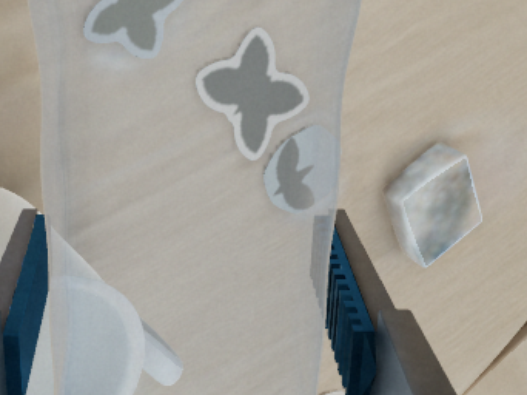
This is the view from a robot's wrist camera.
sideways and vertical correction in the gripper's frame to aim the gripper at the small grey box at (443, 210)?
Right by 16.6 cm, then down by 14.5 cm.
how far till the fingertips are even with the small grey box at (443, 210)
Approx. 30.0 cm.
